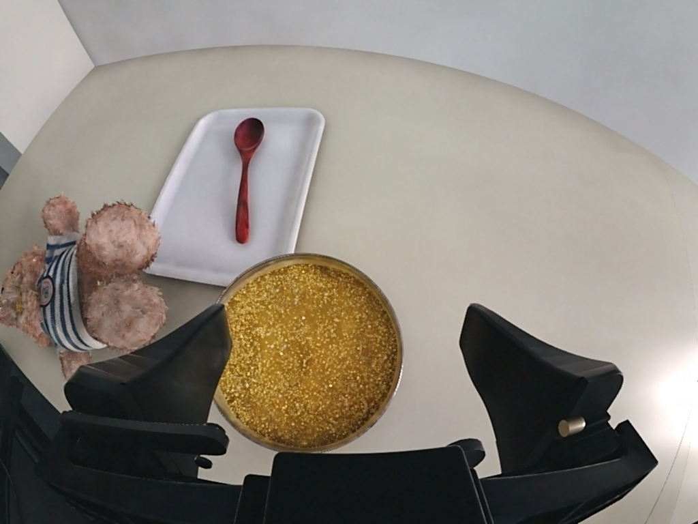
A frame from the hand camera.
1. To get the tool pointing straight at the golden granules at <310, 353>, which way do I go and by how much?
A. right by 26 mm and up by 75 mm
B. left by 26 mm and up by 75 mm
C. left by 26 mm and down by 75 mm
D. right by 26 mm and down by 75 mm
C
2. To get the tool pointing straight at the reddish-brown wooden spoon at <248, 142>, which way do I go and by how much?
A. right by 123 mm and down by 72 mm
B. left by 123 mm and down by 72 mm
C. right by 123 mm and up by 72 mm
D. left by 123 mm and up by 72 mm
D
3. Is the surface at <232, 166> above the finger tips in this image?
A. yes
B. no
A
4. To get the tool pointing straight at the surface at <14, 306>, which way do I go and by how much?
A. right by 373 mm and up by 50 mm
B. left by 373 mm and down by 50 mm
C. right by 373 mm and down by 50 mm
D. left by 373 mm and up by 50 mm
B
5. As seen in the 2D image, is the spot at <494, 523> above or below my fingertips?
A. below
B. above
A
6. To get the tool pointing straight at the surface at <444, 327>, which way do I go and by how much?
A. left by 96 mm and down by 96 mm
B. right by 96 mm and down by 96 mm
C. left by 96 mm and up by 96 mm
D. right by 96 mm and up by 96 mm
B
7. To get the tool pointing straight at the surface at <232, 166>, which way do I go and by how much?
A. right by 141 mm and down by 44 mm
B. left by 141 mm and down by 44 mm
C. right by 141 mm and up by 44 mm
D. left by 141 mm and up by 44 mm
D
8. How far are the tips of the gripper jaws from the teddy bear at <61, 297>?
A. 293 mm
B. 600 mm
A
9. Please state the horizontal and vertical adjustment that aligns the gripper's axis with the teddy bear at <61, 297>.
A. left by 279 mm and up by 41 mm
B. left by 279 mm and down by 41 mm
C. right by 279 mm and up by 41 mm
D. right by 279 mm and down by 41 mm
B
